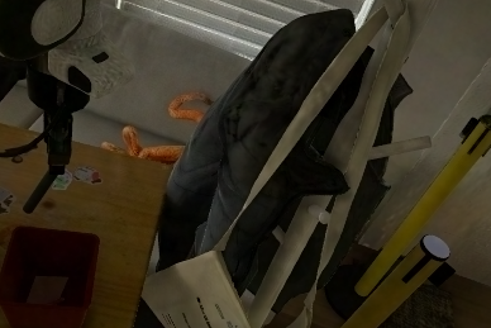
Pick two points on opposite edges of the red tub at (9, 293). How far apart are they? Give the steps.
Physical size ≈ 13.0 cm
Edges: (0, 274), (93, 285)
Size in the image = √((93 - 0)² + (285 - 274)²) = 94 px
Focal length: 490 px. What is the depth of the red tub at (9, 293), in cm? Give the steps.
Depth = focal length × physical size / size in the image = 490 × 13.0 / 94 = 67.8 cm
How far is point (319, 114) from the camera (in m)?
0.642
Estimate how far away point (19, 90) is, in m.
1.909
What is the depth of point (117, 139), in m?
1.844
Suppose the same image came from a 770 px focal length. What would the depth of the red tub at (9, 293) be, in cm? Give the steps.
Depth = focal length × physical size / size in the image = 770 × 13.0 / 94 = 106.5 cm
